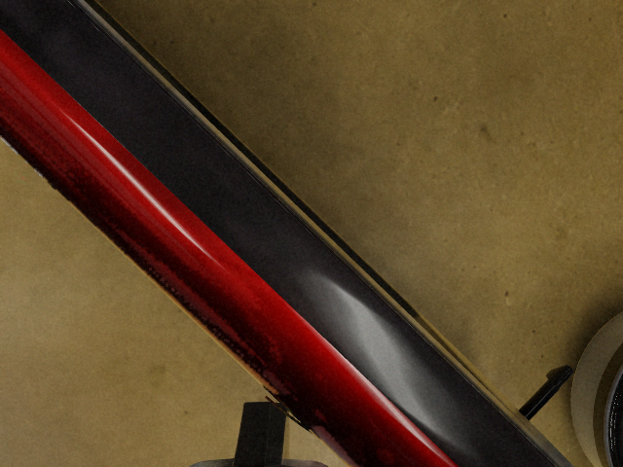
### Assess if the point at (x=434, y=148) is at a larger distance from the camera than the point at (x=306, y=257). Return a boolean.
True

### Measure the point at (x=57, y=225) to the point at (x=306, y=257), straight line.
About 316 millimetres

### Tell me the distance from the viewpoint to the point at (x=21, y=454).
About 433 millimetres

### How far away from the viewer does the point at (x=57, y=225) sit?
About 428 millimetres

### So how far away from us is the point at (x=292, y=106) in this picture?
About 428 millimetres

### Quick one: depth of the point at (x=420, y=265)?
About 432 millimetres

